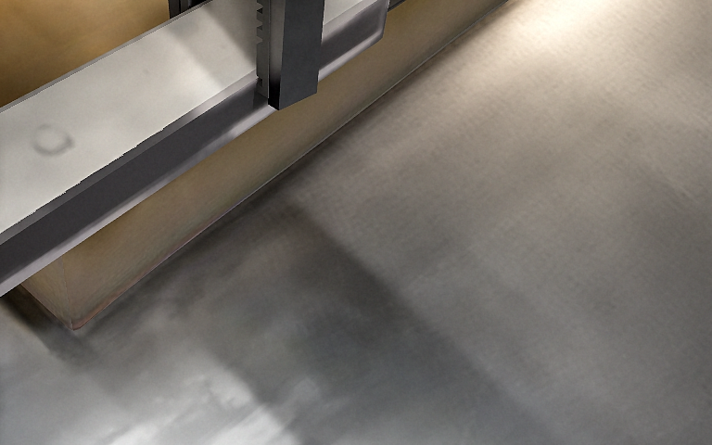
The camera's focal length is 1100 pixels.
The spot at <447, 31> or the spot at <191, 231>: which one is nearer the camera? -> spot at <191, 231>
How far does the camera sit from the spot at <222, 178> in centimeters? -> 32.8
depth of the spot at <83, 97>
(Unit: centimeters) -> 23.1
